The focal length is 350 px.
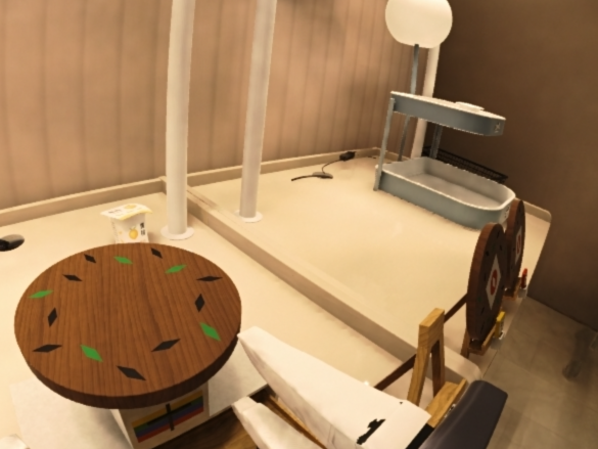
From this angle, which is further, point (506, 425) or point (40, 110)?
point (506, 425)

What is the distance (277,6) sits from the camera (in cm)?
74.9

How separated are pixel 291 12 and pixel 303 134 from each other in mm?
349

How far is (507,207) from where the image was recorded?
0.817 metres

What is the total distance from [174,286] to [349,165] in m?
0.966

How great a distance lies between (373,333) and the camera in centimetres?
39.7

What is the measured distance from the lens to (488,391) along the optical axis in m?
0.092

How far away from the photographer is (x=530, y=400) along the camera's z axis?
1.300 metres

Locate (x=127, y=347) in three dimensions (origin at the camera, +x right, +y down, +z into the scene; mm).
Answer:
(-83, 61, 151)

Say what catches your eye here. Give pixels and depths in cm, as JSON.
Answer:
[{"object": "tray", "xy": [443, 180], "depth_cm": 109.2}, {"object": "round brown disc", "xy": [492, 284], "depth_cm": 36.0}]

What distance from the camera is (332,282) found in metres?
0.458

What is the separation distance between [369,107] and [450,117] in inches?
19.68

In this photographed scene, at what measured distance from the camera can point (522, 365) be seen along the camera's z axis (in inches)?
59.72

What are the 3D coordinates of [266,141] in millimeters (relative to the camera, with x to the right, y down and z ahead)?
(-85, -217, 905)

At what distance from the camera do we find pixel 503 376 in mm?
1448

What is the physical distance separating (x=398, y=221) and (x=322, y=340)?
1.389 feet

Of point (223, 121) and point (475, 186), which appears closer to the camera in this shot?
point (223, 121)
